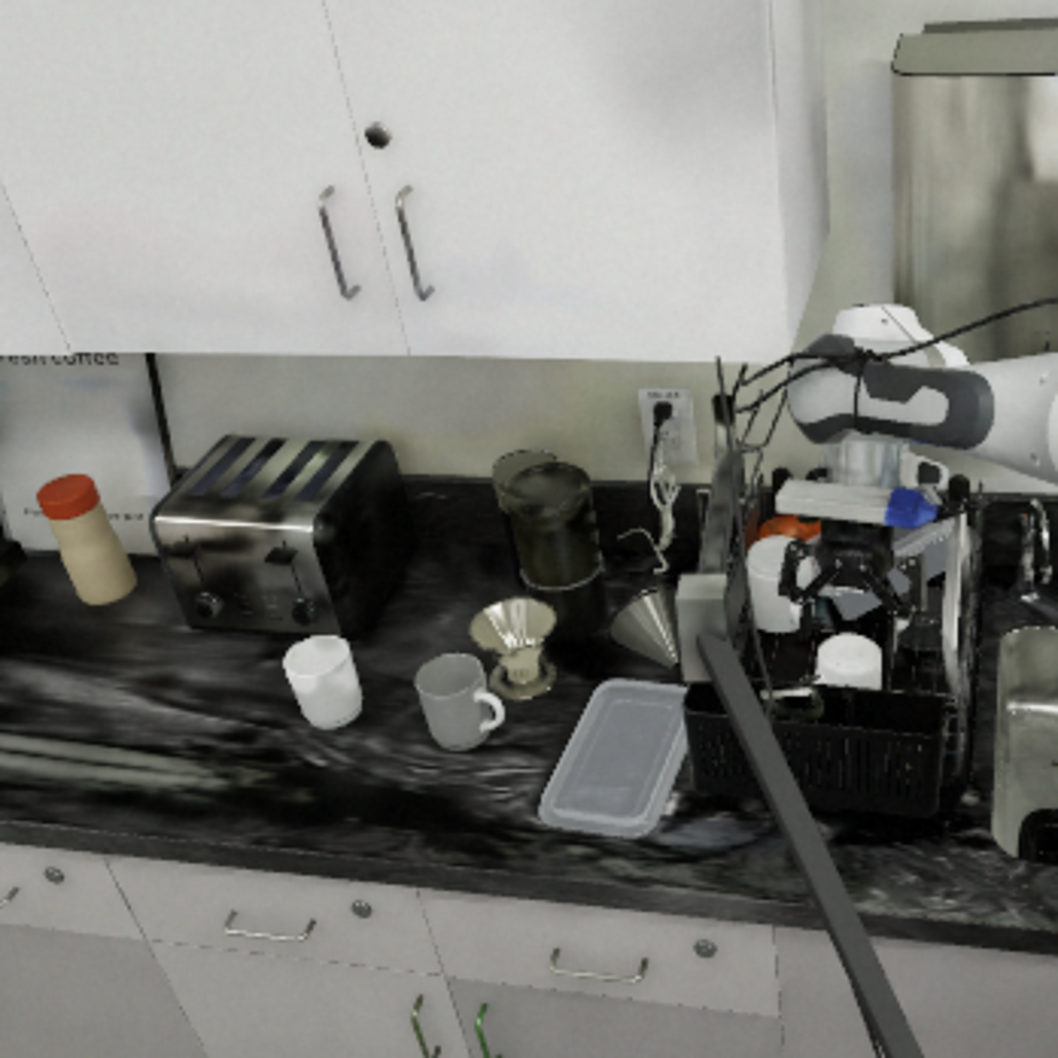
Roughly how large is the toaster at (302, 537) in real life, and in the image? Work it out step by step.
Actual size ≈ 35.9 cm
Opposite edges: (149, 533), (418, 541)
Apparent size = √((418 - 149)² + (541 - 533)²) = 269 px
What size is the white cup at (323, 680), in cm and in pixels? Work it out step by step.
Actual size ≈ 11.4 cm
Opposite edges: (310, 639), (339, 726)
Apparent size = √((339 - 310)² + (726 - 639)²) = 92 px
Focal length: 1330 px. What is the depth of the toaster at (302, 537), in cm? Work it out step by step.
Depth = focal length · actual size / apparent size = 1330 · 35.9 / 269 = 177.5 cm
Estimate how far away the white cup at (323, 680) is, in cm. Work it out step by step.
Depth = focal length · actual size / apparent size = 1330 · 11.4 / 92 = 164.8 cm
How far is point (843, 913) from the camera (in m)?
0.89
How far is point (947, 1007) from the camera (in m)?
1.40
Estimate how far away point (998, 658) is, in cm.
161.0
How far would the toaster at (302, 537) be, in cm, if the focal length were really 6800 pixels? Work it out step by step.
Depth = focal length · actual size / apparent size = 6800 · 35.9 / 269 = 907.5 cm
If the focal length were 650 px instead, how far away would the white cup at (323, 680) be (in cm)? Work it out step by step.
Depth = focal length · actual size / apparent size = 650 · 11.4 / 92 = 80.5 cm
